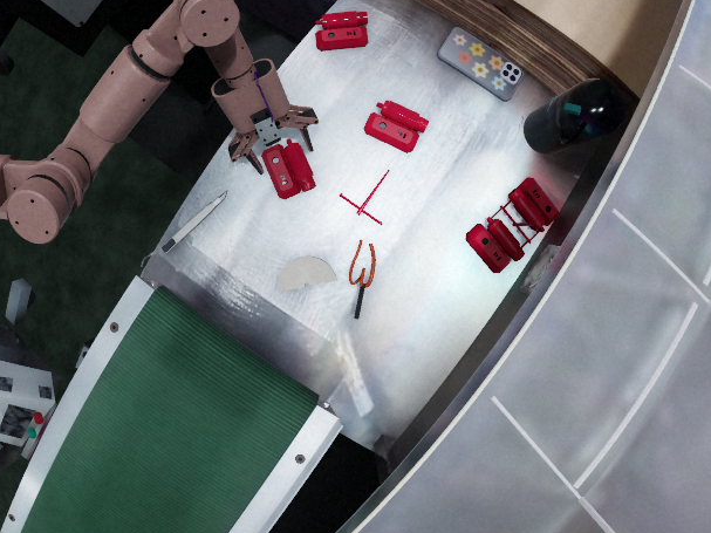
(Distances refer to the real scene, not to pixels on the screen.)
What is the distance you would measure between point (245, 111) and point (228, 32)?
0.178 meters

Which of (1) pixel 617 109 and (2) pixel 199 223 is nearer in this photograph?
(1) pixel 617 109

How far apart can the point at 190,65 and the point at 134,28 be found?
28.0cm

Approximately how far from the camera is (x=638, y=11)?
19.53 inches

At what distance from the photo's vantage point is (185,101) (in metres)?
1.124

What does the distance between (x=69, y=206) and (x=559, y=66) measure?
0.747 metres

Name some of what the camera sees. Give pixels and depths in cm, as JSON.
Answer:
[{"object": "white half disc", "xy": [303, 273], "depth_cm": 68.6}, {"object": "phone", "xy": [465, 62], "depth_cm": 65.7}, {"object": "black water bottle", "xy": [556, 122], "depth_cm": 55.8}]

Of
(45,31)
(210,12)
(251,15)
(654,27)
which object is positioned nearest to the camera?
(210,12)

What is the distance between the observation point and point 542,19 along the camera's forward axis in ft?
1.644

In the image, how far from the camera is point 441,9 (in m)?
0.637

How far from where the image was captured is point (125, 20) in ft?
1.904

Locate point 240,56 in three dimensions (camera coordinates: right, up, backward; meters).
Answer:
(-0.139, 0.250, -0.434)

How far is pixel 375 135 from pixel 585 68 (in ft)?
1.243

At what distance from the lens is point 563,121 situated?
21.00 inches

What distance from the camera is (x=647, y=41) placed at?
50.0 centimetres

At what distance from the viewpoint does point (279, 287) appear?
68.6 centimetres

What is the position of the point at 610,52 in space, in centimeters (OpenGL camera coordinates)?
(40.8, 34.1, -50.3)

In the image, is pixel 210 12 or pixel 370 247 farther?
pixel 370 247
